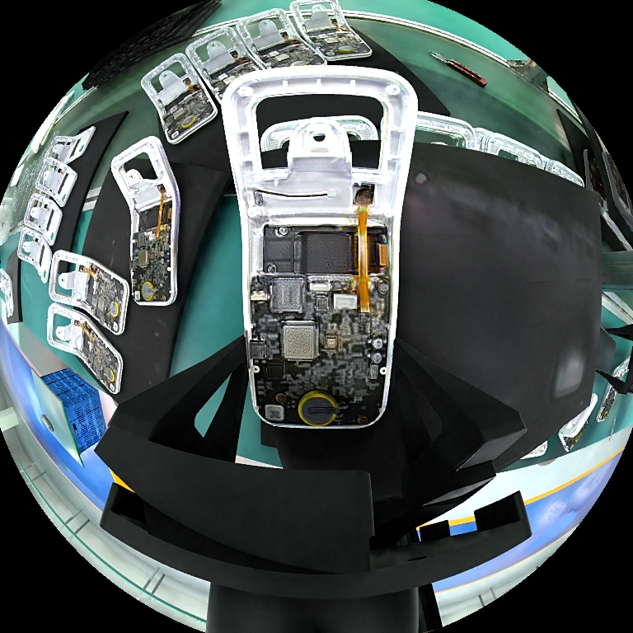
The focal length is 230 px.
How much do the fingers need to go left or right to get in line with the white housing seen at (339, 55)? Answer in m.
Answer:
right by 0.023 m
With 0.13 m more along my pointing direction, would I still be short of the white housing seen at (339, 55)?
Answer:
yep
